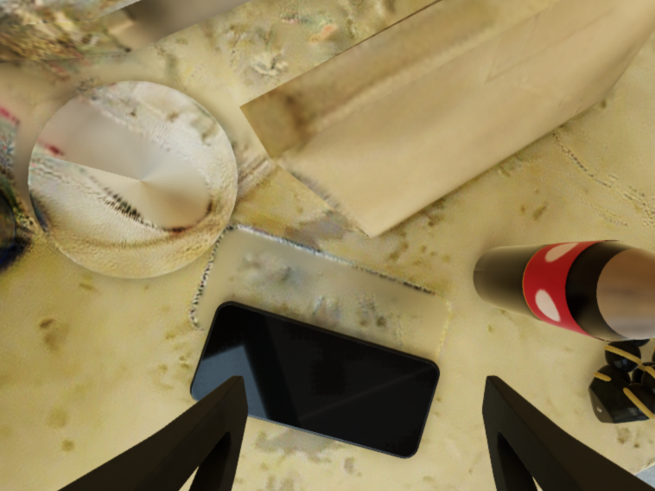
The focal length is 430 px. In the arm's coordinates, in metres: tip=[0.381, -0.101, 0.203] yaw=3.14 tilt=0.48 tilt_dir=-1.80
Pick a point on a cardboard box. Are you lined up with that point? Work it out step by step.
Cardboard box: pixel (413, 114)
Going straight down, the gripper lands at: (339, 306)
Error right in the image ≈ 0.027 m
Error up in the image ≈ 0.102 m
Image right, in the arm's axes = (cos(yaw), sin(yaw)) = (cos(3.14), sin(3.14)) = (-1.000, 0.002)
Image up, in the arm's axes = (-sin(yaw), cos(yaw)) = (-0.002, -1.000)
Move = error right · image right + error up · image up = 0.027 · (-1.000, 0.002) + 0.102 · (-0.002, -1.000) = (-0.027, -0.102) m
Target = tip + move = (0.381, -0.101) + (-0.027, -0.102) = (0.354, -0.203) m
Distance to move = √((-0.027)² + (-0.102)²) = 0.106 m
Lined up (within 0.02 m)? 0.106 ≥ 0.02, so no
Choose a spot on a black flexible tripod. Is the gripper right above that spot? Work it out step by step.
Black flexible tripod: pixel (642, 389)
Going straight down, the gripper lands at: (339, 306)
Error right in the image ≈ 0.221 m
Error up in the image ≈ -0.059 m
Image right, in the arm's axes = (cos(yaw), sin(yaw)) = (cos(3.14), sin(3.14)) = (-1.000, 0.002)
Image up, in the arm's axes = (-sin(yaw), cos(yaw)) = (-0.002, -1.000)
Move = error right · image right + error up · image up = 0.221 · (-1.000, 0.002) + (-0.059) · (-0.002, -1.000) = (-0.221, 0.059) m
Target = tip + move = (0.381, -0.101) + (-0.221, 0.059) = (0.160, -0.042) m
Distance to move = √((-0.221)² + 0.059²) = 0.229 m
Lined up (within 0.02 m)? 0.229 ≥ 0.02, so no
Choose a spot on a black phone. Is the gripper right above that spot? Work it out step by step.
Black phone: pixel (393, 416)
Going straight down, the gripper lands at: (339, 306)
Error right in the image ≈ 0.041 m
Error up in the image ≈ -0.084 m
Image right, in the arm's axes = (cos(yaw), sin(yaw)) = (cos(3.14), sin(3.14)) = (-1.000, 0.002)
Image up, in the arm's axes = (-sin(yaw), cos(yaw)) = (-0.002, -1.000)
Move = error right · image right + error up · image up = 0.041 · (-1.000, 0.002) + (-0.084) · (-0.002, -1.000) = (-0.041, 0.084) m
Target = tip + move = (0.381, -0.101) + (-0.041, 0.084) = (0.340, -0.017) m
Distance to move = √((-0.041)² + 0.084²) = 0.093 m
Lined up (within 0.02 m)? 0.093 ≥ 0.02, so no
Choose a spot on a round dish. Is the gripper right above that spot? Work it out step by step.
Round dish: pixel (130, 203)
Going straight down, the gripper lands at: (339, 306)
Error right in the image ≈ -0.156 m
Error up in the image ≈ 0.078 m
Image right, in the arm's axes = (cos(yaw), sin(yaw)) = (cos(3.14), sin(3.14)) = (-1.000, 0.002)
Image up, in the arm's axes = (-sin(yaw), cos(yaw)) = (-0.002, -1.000)
Move = error right · image right + error up · image up = -0.156 · (-1.000, 0.002) + 0.078 · (-0.002, -1.000) = (0.156, -0.078) m
Target = tip + move = (0.381, -0.101) + (0.156, -0.078) = (0.537, -0.179) m
Distance to move = √(0.156² + (-0.078)²) = 0.174 m
Lined up (within 0.02 m)? 0.174 ≥ 0.02, so no
